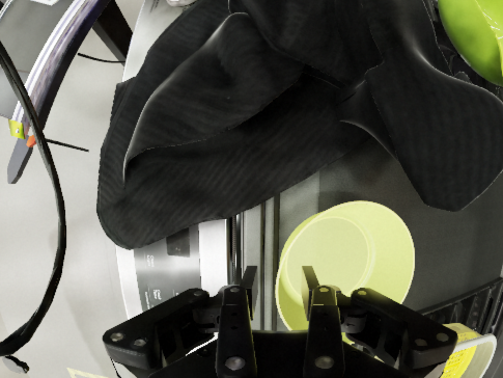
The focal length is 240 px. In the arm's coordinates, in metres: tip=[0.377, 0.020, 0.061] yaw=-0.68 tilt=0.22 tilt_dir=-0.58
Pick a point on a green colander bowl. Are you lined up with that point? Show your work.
Green colander bowl: pixel (481, 37)
Spot straight below the gripper: (278, 277)
Gap right in the image ≈ 0.213 m
Gap up in the image ≈ 0.229 m
Image right, in the arm's axes = (cos(yaw), sin(yaw)) = (cos(-0.68), sin(-0.68)) = (0.778, -0.629)
Image up, in the arm's axes = (-sin(yaw), cos(yaw)) = (0.629, 0.778)
Move = gap right × image right + gap up × image up = 0.213 × (0.778, -0.629) + 0.229 × (0.629, 0.778) = (0.310, 0.044) m
Goal = tip + move = (0.377, 0.020) + (0.310, 0.044) = (0.687, 0.064) m
Length of the move = √(0.310² + 0.044²) = 0.313 m
Lined up (within 0.02 m)? 0.313 ≥ 0.02, so no
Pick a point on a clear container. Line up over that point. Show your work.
Clear container: pixel (474, 376)
Spot straight below the gripper: (278, 277)
Gap right in the image ≈ 0.327 m
Gap up in the image ≈ -0.239 m
Image right, in the arm's axes = (cos(yaw), sin(yaw)) = (cos(-0.68), sin(-0.68)) = (0.778, -0.629)
Image up, in the arm's axes = (-sin(yaw), cos(yaw)) = (0.629, 0.778)
Move = gap right × image right + gap up × image up = 0.327 × (0.778, -0.629) + (-0.239) × (0.629, 0.778) = (0.104, -0.392) m
Goal = tip + move = (0.377, 0.020) + (0.104, -0.392) = (0.481, -0.372) m
Length of the move = √(0.104² + (-0.392)²) = 0.406 m
Lined up before the move (within 0.02 m)? 0.406 ≥ 0.02, so no
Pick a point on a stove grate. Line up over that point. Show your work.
Stove grate: pixel (468, 305)
Spot straight below the gripper: (278, 277)
Gap right in the image ≈ 0.325 m
Gap up in the image ≈ -0.125 m
Image right, in the arm's axes = (cos(yaw), sin(yaw)) = (cos(-0.68), sin(-0.68)) = (0.778, -0.629)
Image up, in the arm's axes = (-sin(yaw), cos(yaw)) = (0.629, 0.778)
Move = gap right × image right + gap up × image up = 0.325 × (0.778, -0.629) + (-0.125) × (0.629, 0.778) = (0.174, -0.302) m
Goal = tip + move = (0.377, 0.020) + (0.174, -0.302) = (0.551, -0.282) m
Length of the move = √(0.174² + (-0.302)²) = 0.349 m
Lined up before the move (within 0.02 m)? 0.349 ≥ 0.02, so no
